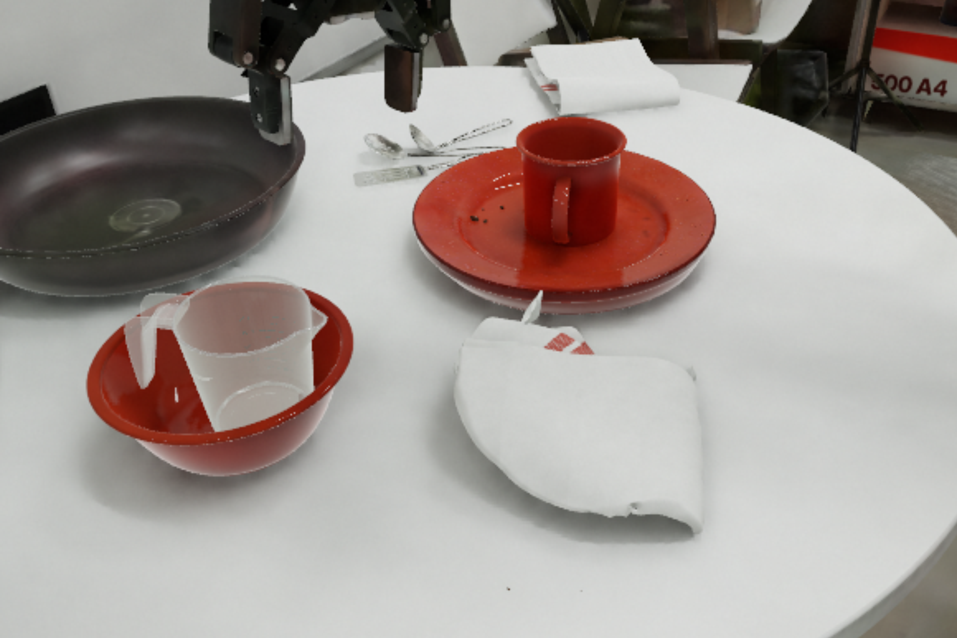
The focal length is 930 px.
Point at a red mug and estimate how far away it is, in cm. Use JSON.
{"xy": [576, 167], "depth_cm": 73.7}
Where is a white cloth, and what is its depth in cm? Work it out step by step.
Pixel: (520, 408)
Opposite edges: (457, 353), (704, 475)
Size in pixels = √((704 − 457)² + (475 − 353)²) = 275 px
Real size ≈ 17.3 cm
Depth = focal length × real size ÷ size in pixels = 930 × 17.3 ÷ 275 = 58.5 cm
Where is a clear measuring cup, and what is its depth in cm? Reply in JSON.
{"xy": [240, 335], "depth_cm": 62.8}
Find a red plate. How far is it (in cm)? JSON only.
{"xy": [672, 216], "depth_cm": 80.6}
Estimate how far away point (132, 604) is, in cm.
51.1
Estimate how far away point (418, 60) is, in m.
0.54
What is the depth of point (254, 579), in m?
0.52
